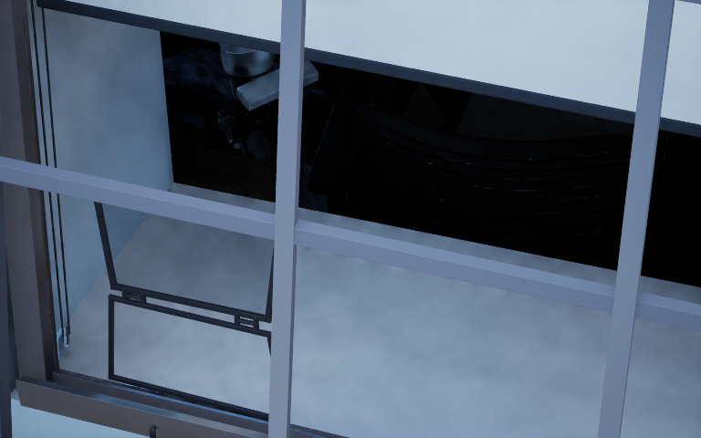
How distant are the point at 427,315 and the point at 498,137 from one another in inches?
27.99

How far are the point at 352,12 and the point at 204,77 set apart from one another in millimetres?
1455

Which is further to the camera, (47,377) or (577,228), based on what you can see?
(577,228)

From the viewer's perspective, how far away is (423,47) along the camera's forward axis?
2621 millimetres

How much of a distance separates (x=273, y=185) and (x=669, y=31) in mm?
1360

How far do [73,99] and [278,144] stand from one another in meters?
0.609

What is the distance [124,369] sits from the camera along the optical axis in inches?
120.74

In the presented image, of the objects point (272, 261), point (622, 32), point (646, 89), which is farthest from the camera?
point (272, 261)

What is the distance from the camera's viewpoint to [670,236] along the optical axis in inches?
135.93

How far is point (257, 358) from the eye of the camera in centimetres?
308.6

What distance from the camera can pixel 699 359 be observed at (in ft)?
10.125

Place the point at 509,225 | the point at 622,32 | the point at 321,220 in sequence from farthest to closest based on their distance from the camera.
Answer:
1. the point at 509,225
2. the point at 321,220
3. the point at 622,32

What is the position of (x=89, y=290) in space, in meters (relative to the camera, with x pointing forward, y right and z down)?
(3.203, -0.360, 0.099)

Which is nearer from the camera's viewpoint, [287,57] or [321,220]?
[287,57]

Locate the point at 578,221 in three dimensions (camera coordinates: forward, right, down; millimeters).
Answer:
(3468, 341, 3)

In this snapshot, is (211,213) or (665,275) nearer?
(211,213)

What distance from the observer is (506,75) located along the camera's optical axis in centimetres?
260.3

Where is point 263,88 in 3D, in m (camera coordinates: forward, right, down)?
(3.745, -0.141, -0.212)

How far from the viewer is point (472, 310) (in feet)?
10.403

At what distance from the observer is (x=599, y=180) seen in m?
3.408

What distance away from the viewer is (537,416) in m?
2.992

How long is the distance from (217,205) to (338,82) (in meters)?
1.645

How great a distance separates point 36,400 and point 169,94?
1.205m
